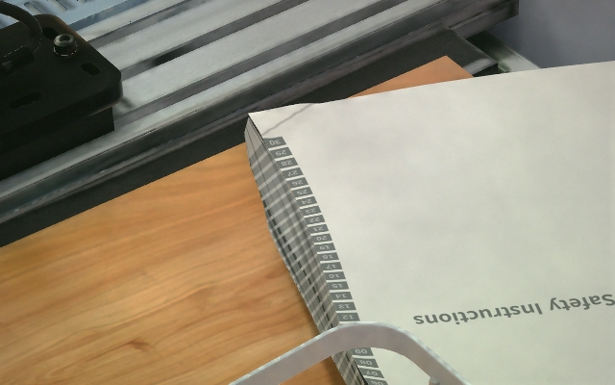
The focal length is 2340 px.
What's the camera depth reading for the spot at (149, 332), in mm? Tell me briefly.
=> 948 mm or so.
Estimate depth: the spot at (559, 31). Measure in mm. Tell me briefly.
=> About 1140 mm.
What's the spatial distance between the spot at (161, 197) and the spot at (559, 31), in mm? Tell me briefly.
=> Somewhere around 237 mm.
